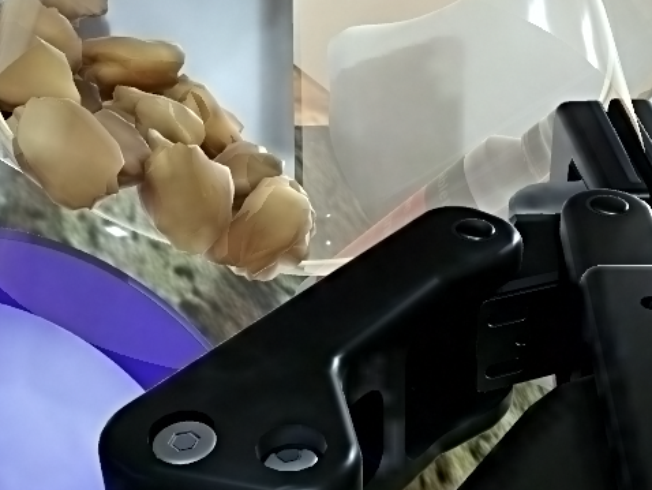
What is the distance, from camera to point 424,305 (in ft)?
0.353

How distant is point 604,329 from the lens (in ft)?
0.303

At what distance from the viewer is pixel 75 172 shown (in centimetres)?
17.9

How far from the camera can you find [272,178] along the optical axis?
206 mm

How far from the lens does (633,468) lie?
7.6 centimetres

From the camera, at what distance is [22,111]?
17.6cm

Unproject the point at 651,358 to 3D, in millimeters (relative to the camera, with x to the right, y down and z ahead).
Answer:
(30, 10, 87)

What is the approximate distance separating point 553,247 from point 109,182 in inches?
3.62

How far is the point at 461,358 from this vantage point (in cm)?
12.2

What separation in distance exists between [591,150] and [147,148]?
9.6 centimetres

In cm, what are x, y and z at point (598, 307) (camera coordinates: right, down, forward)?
(2.7, 0.6, 9.6)

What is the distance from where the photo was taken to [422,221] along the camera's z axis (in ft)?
0.395

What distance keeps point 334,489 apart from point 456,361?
0.142 feet

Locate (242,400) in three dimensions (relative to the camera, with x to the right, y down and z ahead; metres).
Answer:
(-0.008, 0.014, 0.092)

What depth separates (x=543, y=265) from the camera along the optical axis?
120 millimetres
